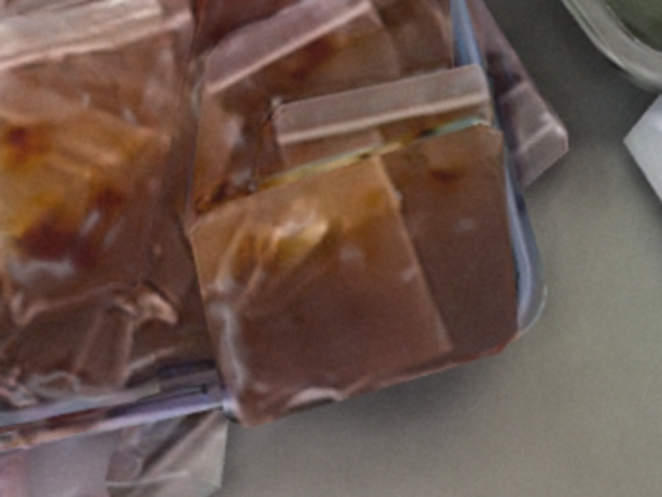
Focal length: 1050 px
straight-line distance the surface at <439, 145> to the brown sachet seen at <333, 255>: 4.9 centimetres.
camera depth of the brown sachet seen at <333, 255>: 33.2 centimetres.
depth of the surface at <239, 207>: 33.0 centimetres.
